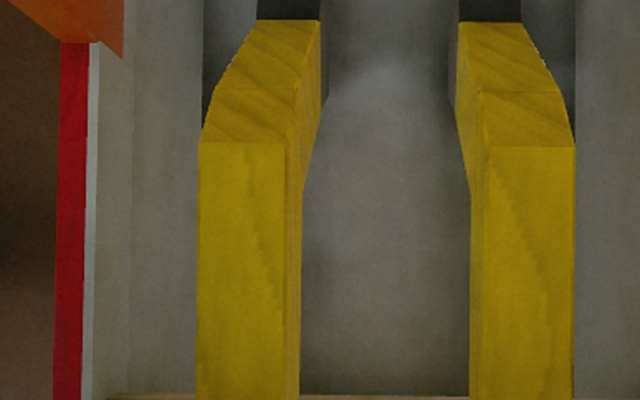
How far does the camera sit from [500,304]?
0.221ft

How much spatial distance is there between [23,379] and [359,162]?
116mm

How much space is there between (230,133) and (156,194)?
0.122 ft

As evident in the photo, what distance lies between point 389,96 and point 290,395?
0.054 m

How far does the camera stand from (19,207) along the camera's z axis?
0.654 ft

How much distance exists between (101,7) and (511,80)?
0.042 metres

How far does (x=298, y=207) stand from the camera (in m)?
0.078

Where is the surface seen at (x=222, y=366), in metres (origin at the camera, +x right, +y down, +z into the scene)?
(-0.008, 0.013, 0.069)

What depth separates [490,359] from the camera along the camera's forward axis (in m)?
0.067

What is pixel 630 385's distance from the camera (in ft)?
0.316

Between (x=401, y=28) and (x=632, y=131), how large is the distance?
0.034 meters

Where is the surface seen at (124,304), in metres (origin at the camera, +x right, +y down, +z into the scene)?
(-0.022, 0.012, 0.098)

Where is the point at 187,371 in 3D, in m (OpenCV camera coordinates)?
(-0.017, 0.022, 0.111)

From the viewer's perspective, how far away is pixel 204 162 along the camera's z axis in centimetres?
7.0

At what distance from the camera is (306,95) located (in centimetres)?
8.5

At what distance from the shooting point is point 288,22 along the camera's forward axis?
0.324 ft

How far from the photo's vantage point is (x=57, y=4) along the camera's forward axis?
80mm
